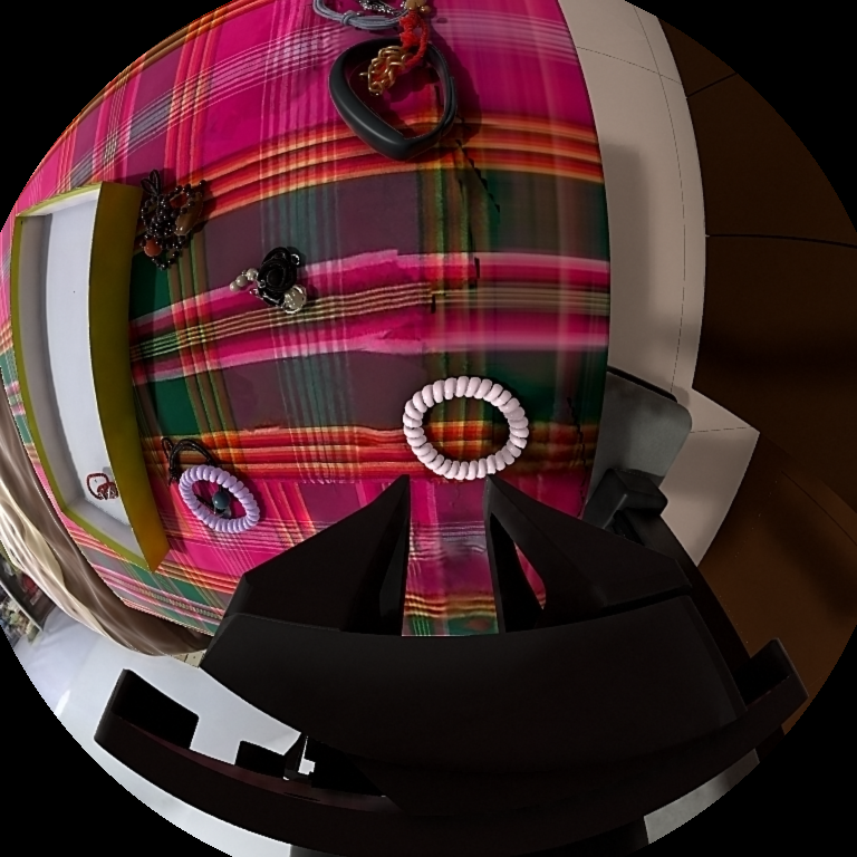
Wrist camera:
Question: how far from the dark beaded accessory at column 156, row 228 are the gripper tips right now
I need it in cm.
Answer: 18.4 centimeters

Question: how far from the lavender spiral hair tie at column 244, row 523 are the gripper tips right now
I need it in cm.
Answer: 14.6 centimeters

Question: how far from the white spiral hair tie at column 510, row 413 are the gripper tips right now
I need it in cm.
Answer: 5.1 centimeters

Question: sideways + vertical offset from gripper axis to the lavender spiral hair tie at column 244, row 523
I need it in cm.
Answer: left 12.5 centimeters / down 6.5 centimeters

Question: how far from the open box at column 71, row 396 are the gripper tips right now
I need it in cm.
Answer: 30.4 centimeters

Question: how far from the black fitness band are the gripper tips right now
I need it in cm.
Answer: 17.4 centimeters

